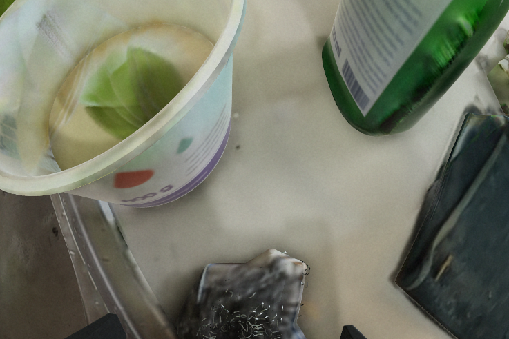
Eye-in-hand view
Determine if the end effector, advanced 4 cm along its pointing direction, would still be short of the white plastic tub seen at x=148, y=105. yes
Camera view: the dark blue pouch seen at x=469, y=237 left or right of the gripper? right
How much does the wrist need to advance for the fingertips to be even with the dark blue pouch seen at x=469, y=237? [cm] about 3.8 cm
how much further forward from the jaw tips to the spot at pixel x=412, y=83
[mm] about 41 mm
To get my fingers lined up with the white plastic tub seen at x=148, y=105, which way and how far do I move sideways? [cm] 4.1 cm left
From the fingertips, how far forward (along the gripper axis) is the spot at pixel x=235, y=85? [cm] about 10.2 cm
